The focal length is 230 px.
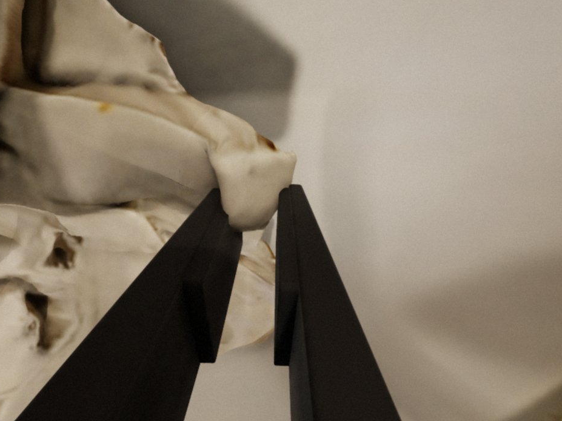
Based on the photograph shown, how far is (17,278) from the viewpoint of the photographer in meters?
0.095

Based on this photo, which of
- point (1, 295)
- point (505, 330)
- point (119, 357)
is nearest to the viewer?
point (119, 357)

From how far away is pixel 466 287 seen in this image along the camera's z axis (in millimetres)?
132

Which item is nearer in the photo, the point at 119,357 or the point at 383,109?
the point at 119,357

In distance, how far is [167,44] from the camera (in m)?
0.112

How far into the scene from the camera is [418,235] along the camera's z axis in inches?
5.70

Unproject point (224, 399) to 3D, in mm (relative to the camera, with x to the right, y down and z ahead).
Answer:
(-39, 130, 148)

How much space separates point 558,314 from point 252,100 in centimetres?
19.1

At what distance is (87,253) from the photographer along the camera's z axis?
0.333 ft

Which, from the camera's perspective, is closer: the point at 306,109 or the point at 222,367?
the point at 306,109

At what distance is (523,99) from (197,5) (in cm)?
14.8

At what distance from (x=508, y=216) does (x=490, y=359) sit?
0.077 m

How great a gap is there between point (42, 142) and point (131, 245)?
54mm

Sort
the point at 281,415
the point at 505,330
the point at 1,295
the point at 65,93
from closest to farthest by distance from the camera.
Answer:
the point at 65,93, the point at 1,295, the point at 505,330, the point at 281,415

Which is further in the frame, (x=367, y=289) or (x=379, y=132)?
(x=367, y=289)

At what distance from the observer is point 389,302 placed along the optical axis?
150 millimetres

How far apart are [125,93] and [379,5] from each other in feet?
0.347

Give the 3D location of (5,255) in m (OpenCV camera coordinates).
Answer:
(-0.117, 0.019, 0.092)

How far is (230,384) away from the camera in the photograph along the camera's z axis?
15.3 centimetres

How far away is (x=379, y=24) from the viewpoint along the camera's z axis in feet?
0.339

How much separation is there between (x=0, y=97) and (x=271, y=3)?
0.105 metres

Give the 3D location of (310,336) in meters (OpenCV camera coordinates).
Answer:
(0.003, 0.015, 0.026)

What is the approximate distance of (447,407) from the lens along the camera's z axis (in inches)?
4.80
